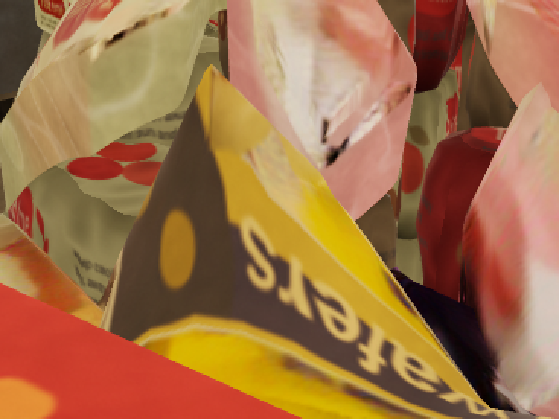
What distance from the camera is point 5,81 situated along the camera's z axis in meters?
1.085

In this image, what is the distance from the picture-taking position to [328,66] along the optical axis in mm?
524

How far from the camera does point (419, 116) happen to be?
64.7 cm

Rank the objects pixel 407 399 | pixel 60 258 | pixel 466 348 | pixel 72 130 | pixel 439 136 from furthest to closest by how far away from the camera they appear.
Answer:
pixel 439 136 → pixel 60 258 → pixel 72 130 → pixel 466 348 → pixel 407 399

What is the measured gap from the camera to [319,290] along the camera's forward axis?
0.467 metres

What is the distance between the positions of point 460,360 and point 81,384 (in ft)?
0.873

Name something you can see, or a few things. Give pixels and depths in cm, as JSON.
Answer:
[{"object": "cream biscuit pack", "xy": [93, 78], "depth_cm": 50.3}]

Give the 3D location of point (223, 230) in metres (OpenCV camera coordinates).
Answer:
(-0.025, 0.009, 0.478)

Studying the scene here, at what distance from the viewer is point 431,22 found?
618mm

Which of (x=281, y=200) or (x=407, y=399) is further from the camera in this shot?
(x=281, y=200)

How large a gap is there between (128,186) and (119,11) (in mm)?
121

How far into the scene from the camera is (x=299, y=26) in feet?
1.733

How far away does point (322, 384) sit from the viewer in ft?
1.414

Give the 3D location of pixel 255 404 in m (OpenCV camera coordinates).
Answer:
(-0.006, 0.046, 0.260)

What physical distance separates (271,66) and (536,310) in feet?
0.552

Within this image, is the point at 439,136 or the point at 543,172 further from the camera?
the point at 439,136

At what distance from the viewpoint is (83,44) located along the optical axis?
1.662 ft
